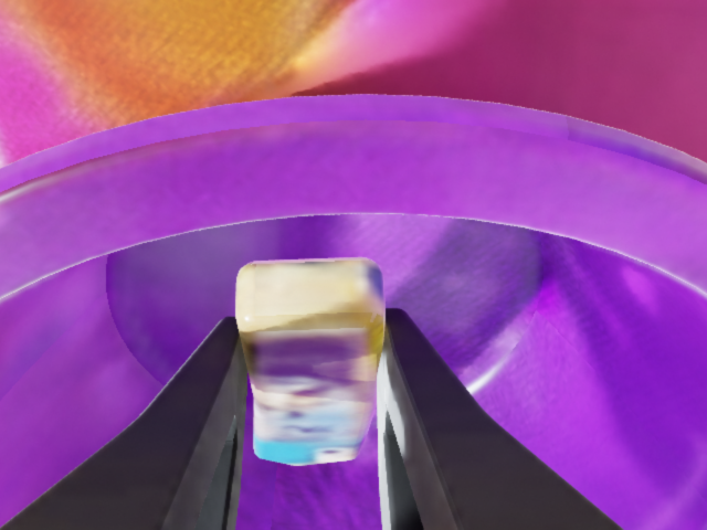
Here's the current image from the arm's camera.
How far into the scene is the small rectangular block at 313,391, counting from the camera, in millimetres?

123 mm

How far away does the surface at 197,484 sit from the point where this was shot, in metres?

0.078 m

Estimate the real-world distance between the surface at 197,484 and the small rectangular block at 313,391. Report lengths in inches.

1.8 in

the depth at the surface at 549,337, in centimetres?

16.7 cm

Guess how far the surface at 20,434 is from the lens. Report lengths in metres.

0.143 m

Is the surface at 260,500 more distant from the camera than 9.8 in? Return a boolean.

false

